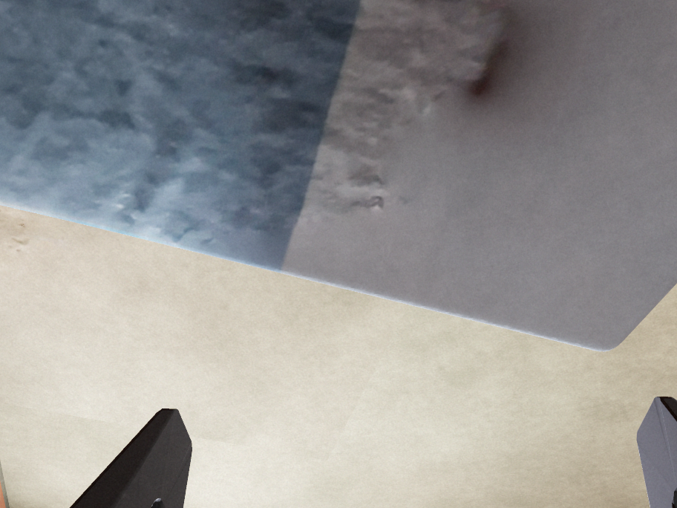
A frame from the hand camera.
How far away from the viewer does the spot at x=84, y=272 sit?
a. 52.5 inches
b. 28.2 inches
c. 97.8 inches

a

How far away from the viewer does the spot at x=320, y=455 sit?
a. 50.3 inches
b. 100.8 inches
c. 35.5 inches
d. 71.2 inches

d

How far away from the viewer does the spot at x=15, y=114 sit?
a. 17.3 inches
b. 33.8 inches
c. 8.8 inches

c

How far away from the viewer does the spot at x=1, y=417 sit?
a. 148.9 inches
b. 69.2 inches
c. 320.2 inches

b

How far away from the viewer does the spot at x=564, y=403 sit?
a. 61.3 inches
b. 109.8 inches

a

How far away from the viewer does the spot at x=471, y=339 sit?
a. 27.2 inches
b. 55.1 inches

b

